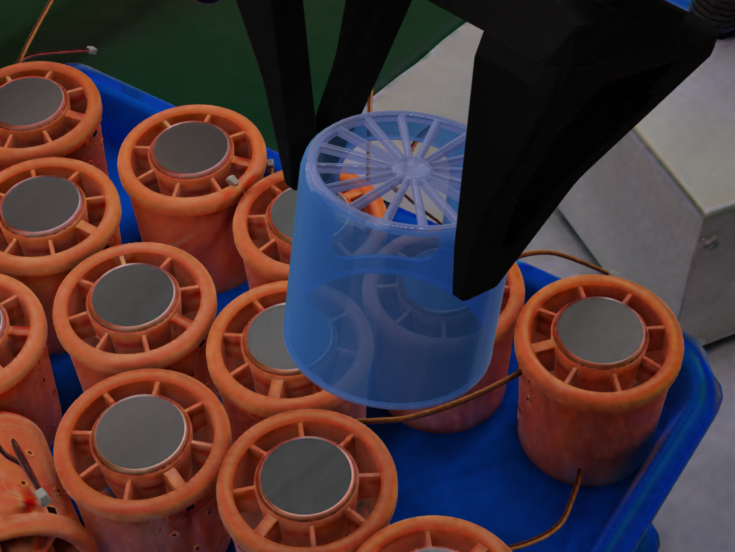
> Work out how much farther point 395,61 lies from the camera than point 644,382 does. Report lengths in metres. Leave out the unit.
0.413
> Tell me the distance from the camera to the clear housing @ 355,281. Report lengths in metres. Leave out the unit.
0.339
> What's the 3D distance the clear housing @ 355,281 to point 644,382 (metres)? Leave out the unit.
0.170
